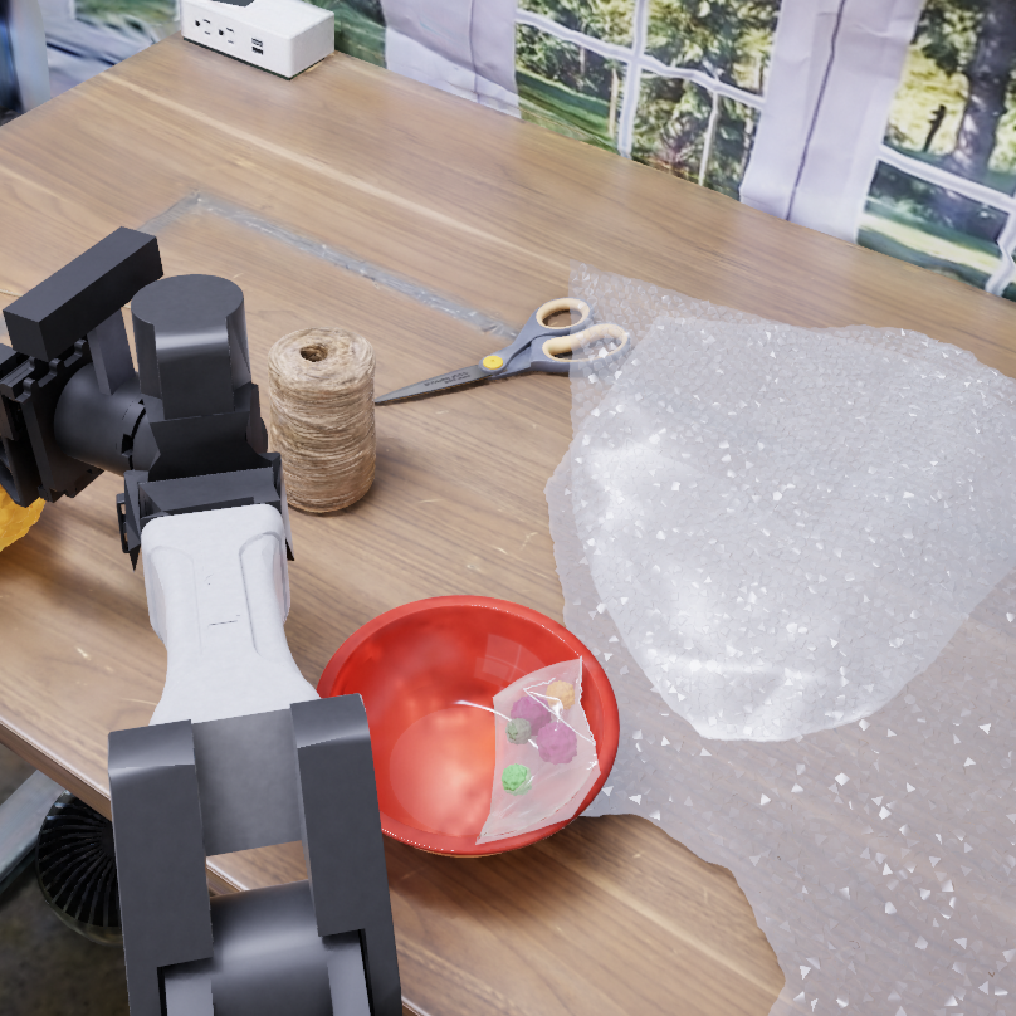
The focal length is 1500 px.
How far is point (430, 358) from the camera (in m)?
1.117
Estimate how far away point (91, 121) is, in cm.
136.4
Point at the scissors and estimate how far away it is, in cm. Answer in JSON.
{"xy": [524, 357], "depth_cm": 111.2}
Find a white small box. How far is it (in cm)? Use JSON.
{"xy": [283, 24], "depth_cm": 142.6}
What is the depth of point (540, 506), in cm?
100.1
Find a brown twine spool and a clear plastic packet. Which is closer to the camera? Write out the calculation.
Brown twine spool: pixel (321, 448), depth ≈ 95.2 cm
Clear plastic packet: pixel (561, 741), depth ≈ 79.9 cm
Comparison: 79.9 < 95.2
Closer to the camera: clear plastic packet
